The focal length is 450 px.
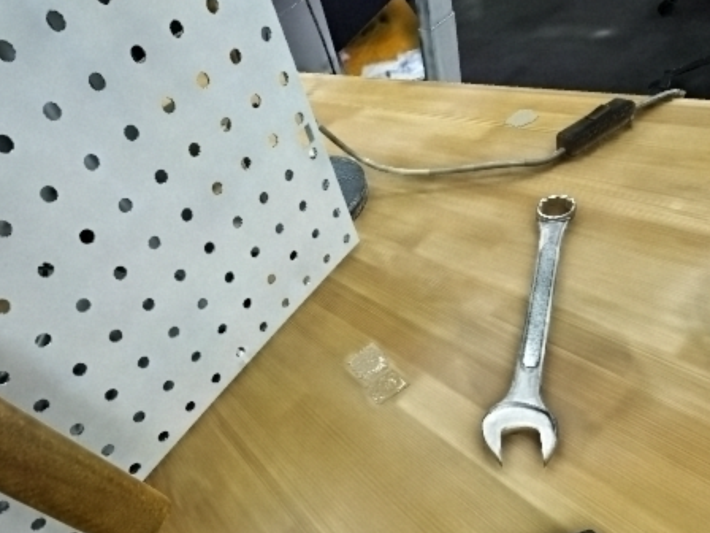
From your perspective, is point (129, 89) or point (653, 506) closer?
point (653, 506)

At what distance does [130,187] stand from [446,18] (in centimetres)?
112.9

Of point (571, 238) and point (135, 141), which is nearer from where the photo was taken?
point (135, 141)

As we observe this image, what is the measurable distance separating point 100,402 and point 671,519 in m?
0.282

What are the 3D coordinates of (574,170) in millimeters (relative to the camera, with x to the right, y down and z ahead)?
(163, -68, 373)

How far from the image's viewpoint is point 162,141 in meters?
0.240

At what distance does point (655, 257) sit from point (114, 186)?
12.20 inches

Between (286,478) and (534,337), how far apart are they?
164 millimetres

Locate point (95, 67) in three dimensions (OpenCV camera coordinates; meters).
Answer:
(-0.121, -0.089, 0.210)

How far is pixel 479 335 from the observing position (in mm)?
281

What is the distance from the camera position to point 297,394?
28.5 centimetres

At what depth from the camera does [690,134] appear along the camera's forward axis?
366mm

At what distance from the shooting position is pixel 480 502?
0.208 meters

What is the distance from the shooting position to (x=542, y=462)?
0.215 metres

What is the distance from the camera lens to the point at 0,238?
189mm

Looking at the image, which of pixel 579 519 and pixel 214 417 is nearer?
pixel 579 519

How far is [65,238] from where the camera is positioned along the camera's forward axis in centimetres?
21.0
